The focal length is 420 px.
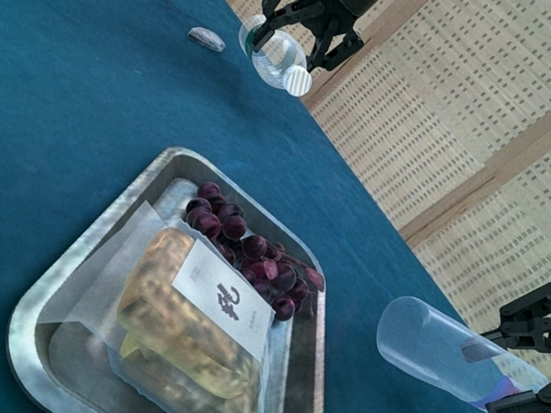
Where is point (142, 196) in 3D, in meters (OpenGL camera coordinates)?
(-0.092, 0.007, -0.292)

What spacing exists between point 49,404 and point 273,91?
686mm

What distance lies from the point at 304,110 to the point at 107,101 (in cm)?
54.0

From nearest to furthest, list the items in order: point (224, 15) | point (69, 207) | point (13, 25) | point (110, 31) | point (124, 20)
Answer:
point (69, 207), point (13, 25), point (110, 31), point (124, 20), point (224, 15)

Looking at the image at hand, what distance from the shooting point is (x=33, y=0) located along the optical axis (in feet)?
1.271

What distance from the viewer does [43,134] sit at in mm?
285

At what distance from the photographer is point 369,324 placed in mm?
447

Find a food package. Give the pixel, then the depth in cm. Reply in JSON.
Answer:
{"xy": [152, 325], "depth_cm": 18.6}

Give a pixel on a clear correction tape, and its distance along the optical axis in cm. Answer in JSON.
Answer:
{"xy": [216, 44], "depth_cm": 67.2}

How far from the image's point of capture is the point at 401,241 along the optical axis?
29.12 inches

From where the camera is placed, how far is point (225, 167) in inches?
17.53

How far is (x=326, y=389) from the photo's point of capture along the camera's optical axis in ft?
1.066

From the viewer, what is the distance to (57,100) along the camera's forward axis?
320 millimetres

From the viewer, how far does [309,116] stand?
0.852m

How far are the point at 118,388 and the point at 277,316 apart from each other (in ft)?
0.456

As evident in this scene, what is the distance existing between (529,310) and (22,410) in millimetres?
404

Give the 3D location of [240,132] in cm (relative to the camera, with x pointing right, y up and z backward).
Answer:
(-4.5, 9.5, -53.8)

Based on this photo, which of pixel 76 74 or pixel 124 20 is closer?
pixel 76 74

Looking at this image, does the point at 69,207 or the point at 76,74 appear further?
the point at 76,74
